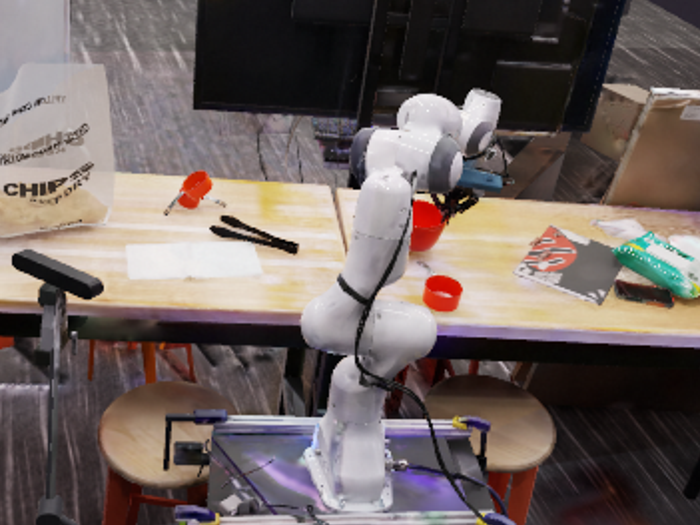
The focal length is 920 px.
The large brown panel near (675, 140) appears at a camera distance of 2.56 m.
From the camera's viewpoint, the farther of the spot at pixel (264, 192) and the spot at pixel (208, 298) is the spot at pixel (264, 192).
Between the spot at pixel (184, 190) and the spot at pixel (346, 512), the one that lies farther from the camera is the spot at pixel (184, 190).
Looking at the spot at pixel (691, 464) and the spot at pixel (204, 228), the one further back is the spot at pixel (691, 464).
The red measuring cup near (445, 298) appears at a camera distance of 2.12 m.
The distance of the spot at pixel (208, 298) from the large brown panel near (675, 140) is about 1.38 m.
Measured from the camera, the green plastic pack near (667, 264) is 2.36 m away.
